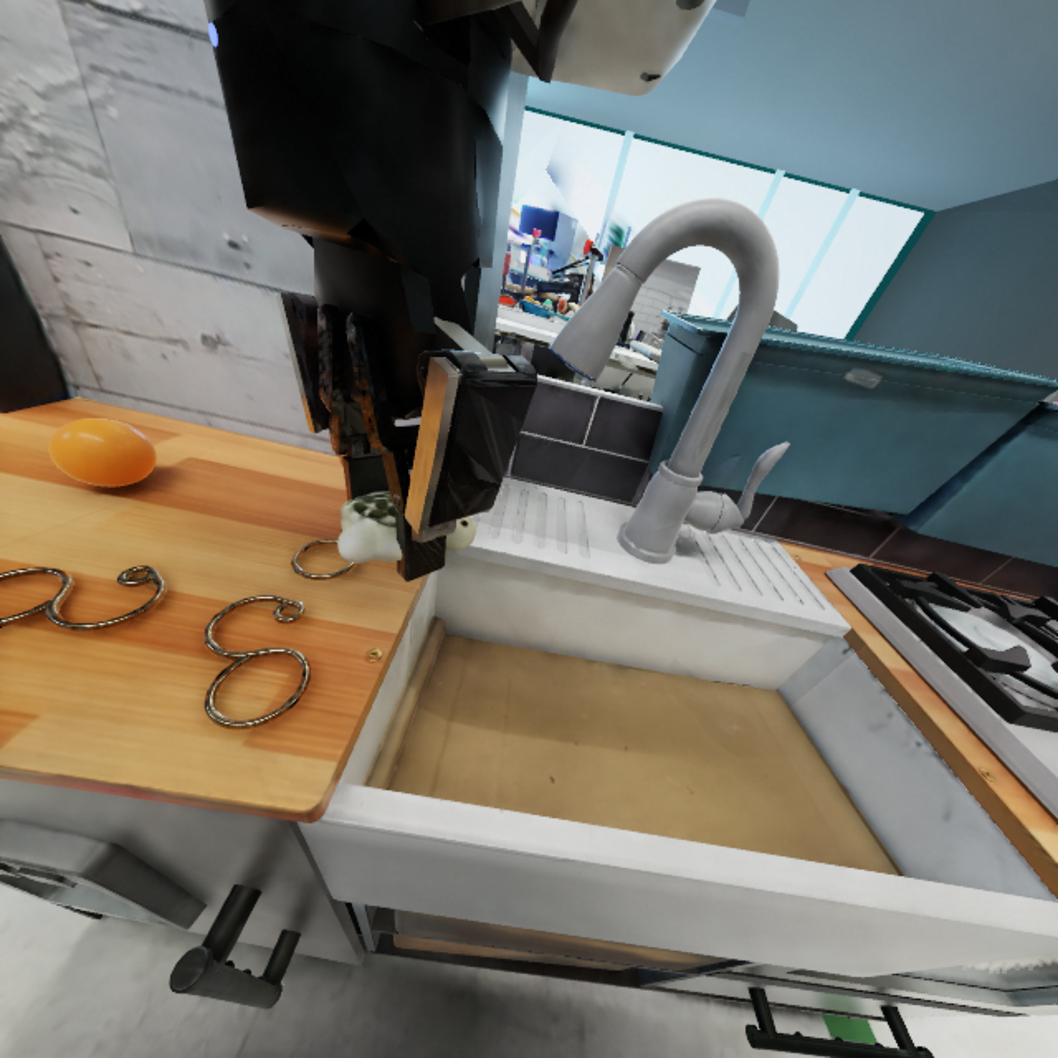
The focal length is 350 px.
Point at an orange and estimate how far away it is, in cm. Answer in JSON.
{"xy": [83, 457], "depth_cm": 20.1}
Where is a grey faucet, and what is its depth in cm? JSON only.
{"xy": [657, 506], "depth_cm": 27.2}
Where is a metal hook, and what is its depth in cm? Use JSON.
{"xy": [53, 605], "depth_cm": 15.5}
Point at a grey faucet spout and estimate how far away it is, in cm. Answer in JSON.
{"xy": [662, 233], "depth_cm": 18.8}
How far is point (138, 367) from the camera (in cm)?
28.7
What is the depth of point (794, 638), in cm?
29.7
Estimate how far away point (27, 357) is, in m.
0.269
